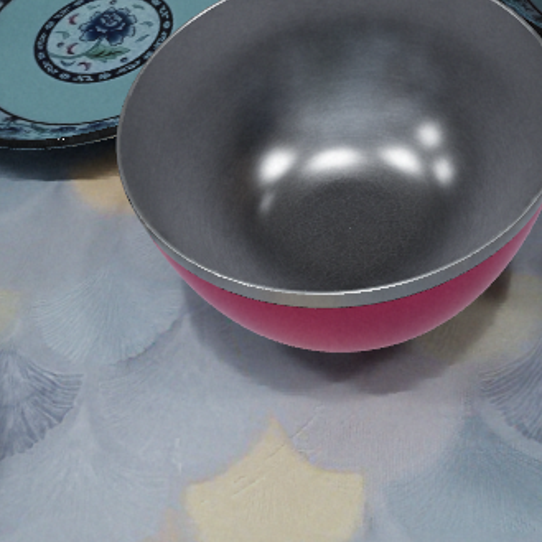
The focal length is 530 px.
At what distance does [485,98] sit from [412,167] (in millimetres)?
34

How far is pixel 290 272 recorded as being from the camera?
189 mm

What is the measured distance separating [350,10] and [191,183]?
0.08m

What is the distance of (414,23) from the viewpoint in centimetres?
19.0

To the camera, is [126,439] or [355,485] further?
[126,439]

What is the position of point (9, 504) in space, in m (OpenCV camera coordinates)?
(-0.083, 0.078, 0.173)

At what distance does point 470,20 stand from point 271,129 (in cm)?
7.6

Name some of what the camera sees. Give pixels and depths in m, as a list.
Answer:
- steel bowl (241, 170): 0.207 m

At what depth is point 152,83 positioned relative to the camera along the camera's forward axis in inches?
7.05

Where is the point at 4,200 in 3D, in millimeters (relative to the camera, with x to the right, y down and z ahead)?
(-111, -26, 252)

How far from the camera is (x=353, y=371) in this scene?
17.5cm

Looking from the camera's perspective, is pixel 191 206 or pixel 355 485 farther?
pixel 191 206

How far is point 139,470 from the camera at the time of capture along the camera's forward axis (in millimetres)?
170

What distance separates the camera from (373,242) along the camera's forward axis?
191 millimetres

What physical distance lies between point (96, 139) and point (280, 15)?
87 millimetres

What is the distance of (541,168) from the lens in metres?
0.15

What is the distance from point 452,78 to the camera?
189mm

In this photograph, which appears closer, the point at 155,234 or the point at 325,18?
the point at 155,234
